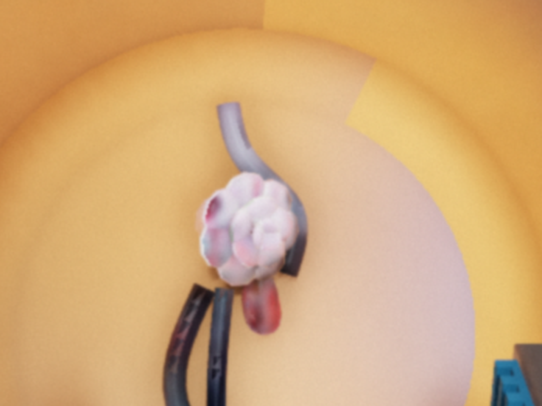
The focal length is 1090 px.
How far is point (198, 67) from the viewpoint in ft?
0.834

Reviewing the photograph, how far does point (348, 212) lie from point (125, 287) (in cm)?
5.5

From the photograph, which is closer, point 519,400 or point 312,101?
point 519,400

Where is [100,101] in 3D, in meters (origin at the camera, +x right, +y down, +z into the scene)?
(-0.040, -0.024, 0.253)

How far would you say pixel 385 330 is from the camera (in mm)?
257

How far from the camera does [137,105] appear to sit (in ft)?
0.841

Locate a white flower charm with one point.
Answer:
[251,240]

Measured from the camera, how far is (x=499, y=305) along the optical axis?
25.3cm

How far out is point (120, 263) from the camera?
25.7 cm

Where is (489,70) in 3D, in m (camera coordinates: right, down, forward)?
(0.045, -0.027, 0.222)

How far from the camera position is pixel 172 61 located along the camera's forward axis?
25.2 centimetres

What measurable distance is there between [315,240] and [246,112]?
34mm

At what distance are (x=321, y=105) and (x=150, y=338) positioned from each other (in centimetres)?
6.8

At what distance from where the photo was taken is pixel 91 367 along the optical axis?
25.6 cm

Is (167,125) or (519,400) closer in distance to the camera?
(519,400)

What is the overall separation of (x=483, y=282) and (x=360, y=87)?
5.3cm

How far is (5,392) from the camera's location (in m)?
0.253

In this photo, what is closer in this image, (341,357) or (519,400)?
(519,400)
